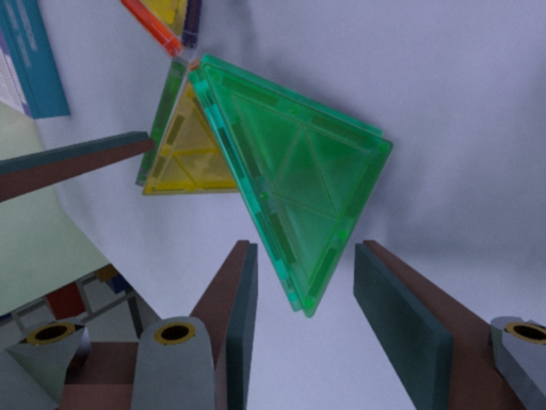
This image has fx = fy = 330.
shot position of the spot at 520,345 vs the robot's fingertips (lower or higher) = lower
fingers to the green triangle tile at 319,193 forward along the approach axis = 0.6 cm
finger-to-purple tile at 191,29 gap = 9.6 cm
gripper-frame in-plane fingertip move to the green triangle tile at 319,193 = right by 0.5 cm; up by 2.6 cm
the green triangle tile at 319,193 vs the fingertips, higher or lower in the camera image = higher
